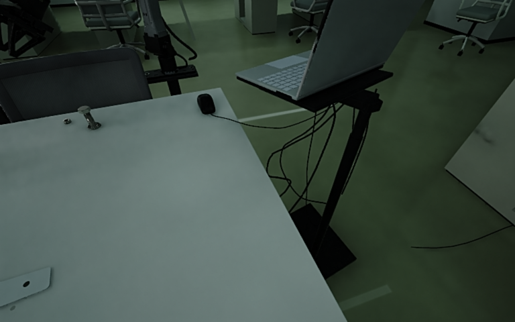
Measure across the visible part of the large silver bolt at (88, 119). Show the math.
True size ≈ 6.6 cm
Opposite edges: (82, 106), (92, 127)
Apparent size = √((92 − 82)² + (127 − 106)²) = 23 px
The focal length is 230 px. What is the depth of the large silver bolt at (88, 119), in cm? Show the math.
Depth = focal length × true size ÷ apparent size = 230 × 6.6 ÷ 23 = 66.0 cm
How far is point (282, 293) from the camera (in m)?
0.386
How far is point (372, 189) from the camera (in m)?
1.475
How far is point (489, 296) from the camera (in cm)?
103.8
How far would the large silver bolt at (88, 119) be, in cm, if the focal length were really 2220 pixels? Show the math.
Depth = focal length × true size ÷ apparent size = 2220 × 6.6 ÷ 23 = 637.0 cm
